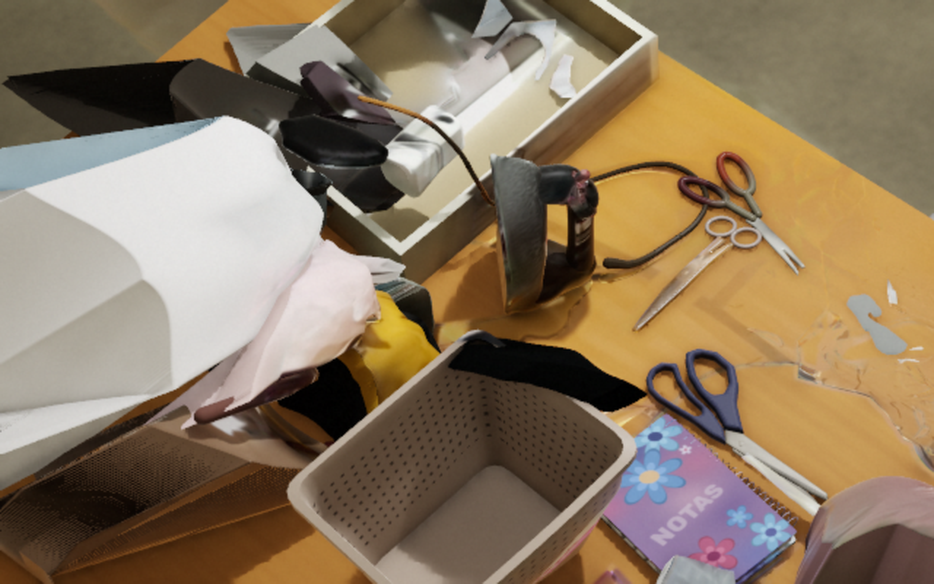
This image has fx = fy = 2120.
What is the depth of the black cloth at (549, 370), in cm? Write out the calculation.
Actual span ≈ 19.4 cm
Edge pixels: (465, 346), (644, 397)
Apparent span = √((644 − 465)² + (397 − 346)²) = 186 px
Depth = focal length × actual span ÷ apparent span = 2120 × 19.4 ÷ 186 = 221.1 cm
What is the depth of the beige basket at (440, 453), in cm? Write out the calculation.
Actual span ≈ 24.6 cm
Edge pixels: (386, 400), (560, 566)
Apparent span = √((560 − 386)² + (566 − 400)²) = 240 px
Depth = focal length × actual span ÷ apparent span = 2120 × 24.6 ÷ 240 = 217.3 cm
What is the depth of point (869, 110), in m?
3.549
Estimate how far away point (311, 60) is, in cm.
258.7
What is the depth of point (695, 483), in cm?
229.4
